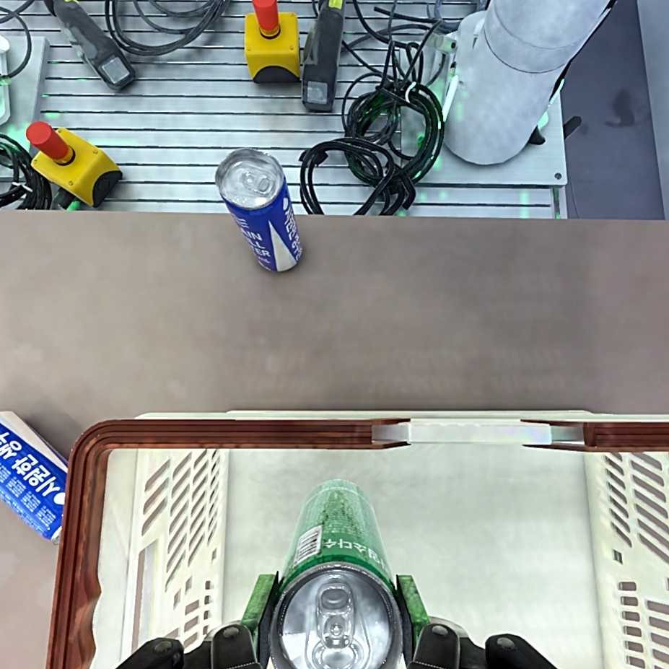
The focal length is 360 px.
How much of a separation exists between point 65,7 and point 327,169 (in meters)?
0.483

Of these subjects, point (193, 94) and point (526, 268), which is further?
point (193, 94)

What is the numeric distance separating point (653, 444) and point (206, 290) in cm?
38.5

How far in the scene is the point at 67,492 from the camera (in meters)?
0.166

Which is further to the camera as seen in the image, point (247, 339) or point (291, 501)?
point (247, 339)

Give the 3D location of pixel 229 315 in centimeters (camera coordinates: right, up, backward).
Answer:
(-11.3, 2.0, -39.6)

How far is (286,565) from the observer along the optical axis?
15.7cm

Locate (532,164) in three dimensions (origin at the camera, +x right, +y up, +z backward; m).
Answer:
(0.303, 0.260, -0.563)

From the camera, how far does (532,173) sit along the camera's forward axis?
56.0 cm

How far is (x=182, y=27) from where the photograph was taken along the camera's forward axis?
625 mm

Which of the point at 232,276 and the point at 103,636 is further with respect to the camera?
the point at 232,276

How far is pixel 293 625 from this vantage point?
13.6 centimetres

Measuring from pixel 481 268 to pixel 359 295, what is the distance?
0.138 meters

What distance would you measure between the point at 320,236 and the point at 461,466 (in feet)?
0.933

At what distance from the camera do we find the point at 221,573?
336 mm

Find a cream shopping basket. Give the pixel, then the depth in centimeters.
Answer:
(532, 496), 35.0 centimeters

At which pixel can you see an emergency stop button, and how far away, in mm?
(273, 32), 543 mm

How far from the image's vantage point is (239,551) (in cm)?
34.6

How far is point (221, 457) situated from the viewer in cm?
34.1
